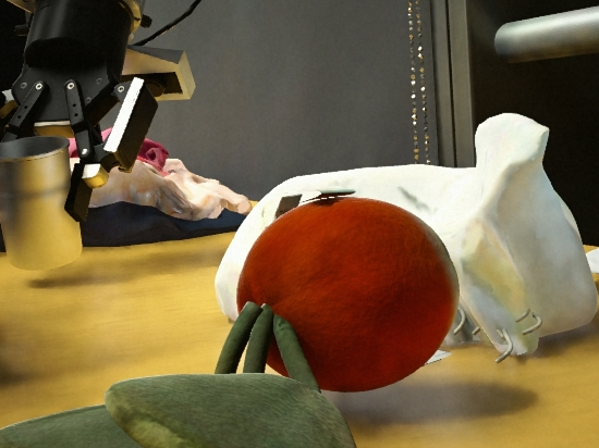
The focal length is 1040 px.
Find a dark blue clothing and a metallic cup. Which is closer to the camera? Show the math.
Dark blue clothing: pixel (132, 227), depth ≈ 92.6 cm
Metallic cup: pixel (22, 191), depth ≈ 70.0 cm
Comparison: 70.0 < 92.6
Closer to the camera: metallic cup
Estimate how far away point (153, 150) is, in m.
1.22
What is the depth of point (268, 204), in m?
0.55
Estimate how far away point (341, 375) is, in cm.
34.7
